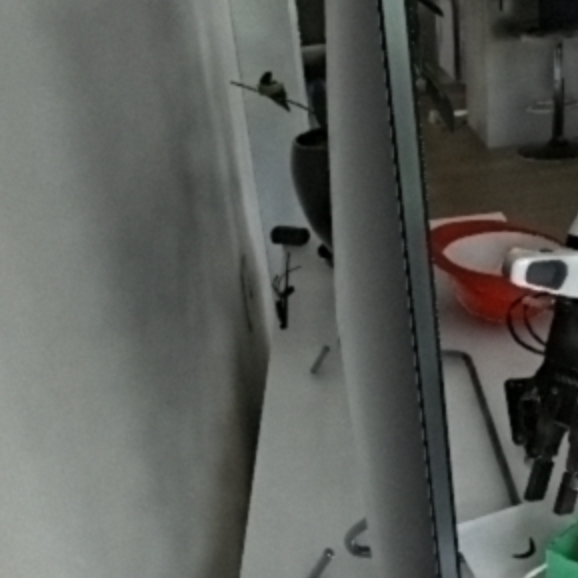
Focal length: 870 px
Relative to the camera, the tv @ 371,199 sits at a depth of 476 mm.
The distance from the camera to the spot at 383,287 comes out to 492 mm.
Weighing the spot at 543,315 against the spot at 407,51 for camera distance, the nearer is the spot at 407,51.
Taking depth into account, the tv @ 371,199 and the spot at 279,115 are 1749 mm apart.
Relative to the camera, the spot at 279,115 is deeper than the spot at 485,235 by 757 mm.
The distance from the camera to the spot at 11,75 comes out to 514 mm.
